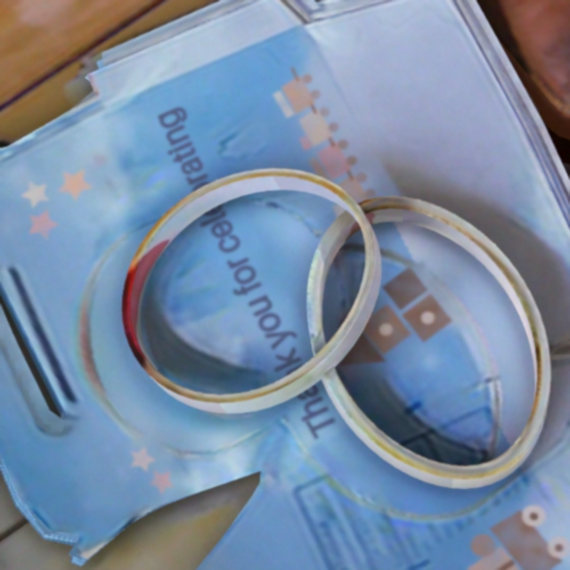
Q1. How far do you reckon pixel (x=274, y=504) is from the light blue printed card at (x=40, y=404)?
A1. Around 3.3 in.

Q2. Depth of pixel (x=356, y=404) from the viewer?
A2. Around 27.4 in.

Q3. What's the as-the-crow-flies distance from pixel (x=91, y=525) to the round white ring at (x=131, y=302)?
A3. Around 2.9 in.

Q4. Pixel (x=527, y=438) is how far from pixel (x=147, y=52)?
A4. Around 7.6 in.

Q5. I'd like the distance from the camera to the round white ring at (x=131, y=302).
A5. Around 27.6 in.

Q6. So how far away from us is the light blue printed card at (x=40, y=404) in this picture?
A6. Around 27.5 in.

